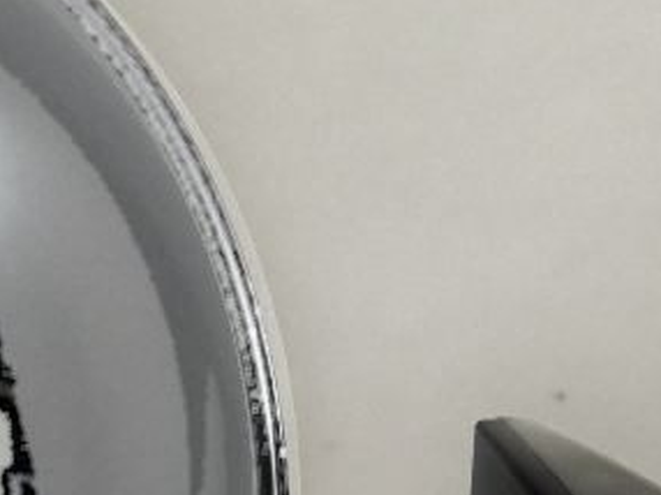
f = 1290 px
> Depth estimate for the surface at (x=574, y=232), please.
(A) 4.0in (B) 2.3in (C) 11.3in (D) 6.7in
(D) 6.7in
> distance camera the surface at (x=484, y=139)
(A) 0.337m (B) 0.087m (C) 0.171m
(C) 0.171m
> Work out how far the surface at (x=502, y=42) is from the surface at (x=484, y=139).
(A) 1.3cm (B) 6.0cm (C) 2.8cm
(A) 1.3cm
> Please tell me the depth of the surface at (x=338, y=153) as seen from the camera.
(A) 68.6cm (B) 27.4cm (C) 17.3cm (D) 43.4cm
(C) 17.3cm
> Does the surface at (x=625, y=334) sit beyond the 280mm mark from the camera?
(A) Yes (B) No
(B) No
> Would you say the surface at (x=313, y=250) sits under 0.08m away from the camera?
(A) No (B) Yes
(A) No
